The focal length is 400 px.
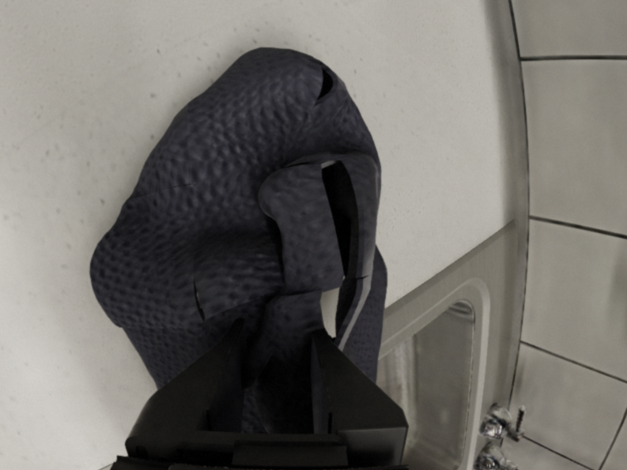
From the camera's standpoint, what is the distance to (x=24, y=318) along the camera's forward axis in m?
0.17

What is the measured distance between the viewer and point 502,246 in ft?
1.45

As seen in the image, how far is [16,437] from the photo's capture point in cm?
17.0

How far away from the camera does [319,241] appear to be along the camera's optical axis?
152 mm

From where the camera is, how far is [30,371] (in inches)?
6.86

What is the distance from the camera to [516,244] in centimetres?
46.8

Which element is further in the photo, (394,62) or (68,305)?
(394,62)

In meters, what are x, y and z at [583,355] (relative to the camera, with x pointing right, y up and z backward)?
(0.379, -0.165, -0.462)

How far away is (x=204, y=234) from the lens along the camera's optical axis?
174 mm

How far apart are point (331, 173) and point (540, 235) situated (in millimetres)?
365

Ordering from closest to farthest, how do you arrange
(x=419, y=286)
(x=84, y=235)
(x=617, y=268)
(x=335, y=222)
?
(x=84, y=235) < (x=335, y=222) < (x=419, y=286) < (x=617, y=268)

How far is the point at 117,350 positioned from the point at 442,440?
54.9cm

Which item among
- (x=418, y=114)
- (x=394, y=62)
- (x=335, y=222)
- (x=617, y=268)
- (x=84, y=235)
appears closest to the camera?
(x=84, y=235)

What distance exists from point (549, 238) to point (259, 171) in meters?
0.43

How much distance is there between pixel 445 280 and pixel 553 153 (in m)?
0.22

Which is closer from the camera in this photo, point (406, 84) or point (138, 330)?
point (138, 330)

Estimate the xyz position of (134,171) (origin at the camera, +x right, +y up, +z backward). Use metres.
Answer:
(-0.093, 0.034, -0.195)

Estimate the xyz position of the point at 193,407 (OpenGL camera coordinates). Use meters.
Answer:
(-0.035, -0.050, -0.107)

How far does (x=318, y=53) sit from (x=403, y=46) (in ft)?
0.29

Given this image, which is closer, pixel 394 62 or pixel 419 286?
pixel 394 62

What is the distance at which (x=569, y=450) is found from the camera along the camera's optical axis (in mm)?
511

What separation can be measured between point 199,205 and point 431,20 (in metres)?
0.27

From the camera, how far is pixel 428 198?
345 millimetres
